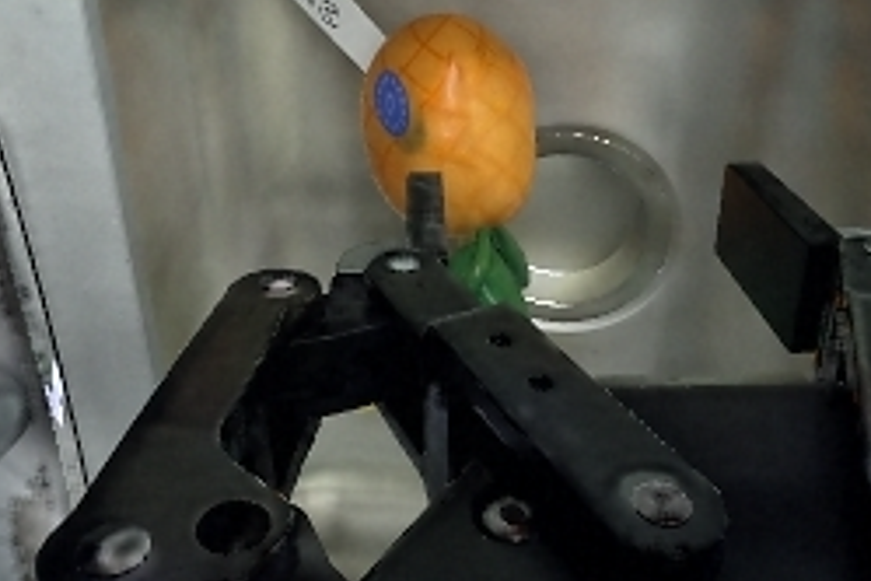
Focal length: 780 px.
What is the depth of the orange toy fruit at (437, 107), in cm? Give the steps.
Real span ≈ 7.8 cm
Opposite edges: (364, 147), (522, 63)
Apparent span = √((522 − 364)² + (147 − 63)²) = 179 px
Depth = focal length × real span / apparent span = 780 × 7.8 / 179 = 34.0 cm
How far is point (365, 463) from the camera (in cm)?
49.1
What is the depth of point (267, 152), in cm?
41.2
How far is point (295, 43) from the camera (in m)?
0.396
